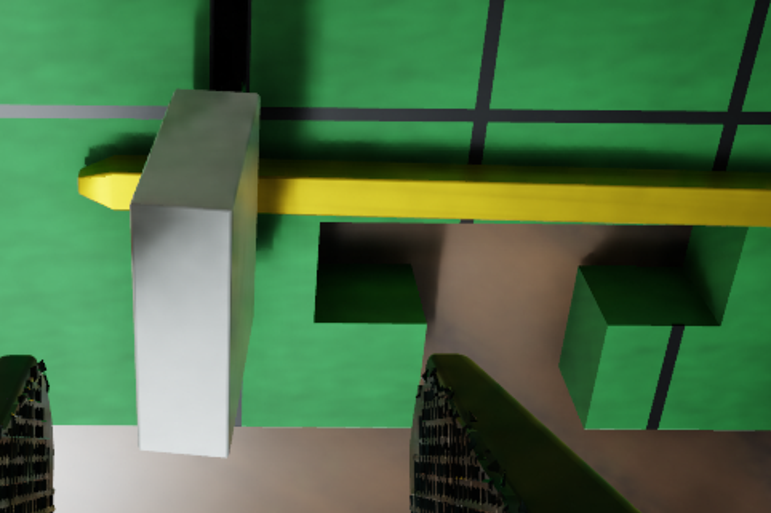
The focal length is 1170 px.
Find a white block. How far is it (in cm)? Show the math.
Position in the image: (192, 361)
Endpoints: (186, 453), (197, 89)
Size in the image = sqrt((197 - 186)^2 + (453 - 89)^2) = 364 px
Physical size: about 3.6 cm
Depth = focal length * physical size / size in the image = 1170 * 3.6 / 364 = 11.6 cm
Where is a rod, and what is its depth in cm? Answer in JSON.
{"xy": [474, 202], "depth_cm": 13.0}
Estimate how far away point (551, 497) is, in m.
0.07
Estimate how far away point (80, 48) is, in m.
0.13
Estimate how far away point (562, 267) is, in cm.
15.8
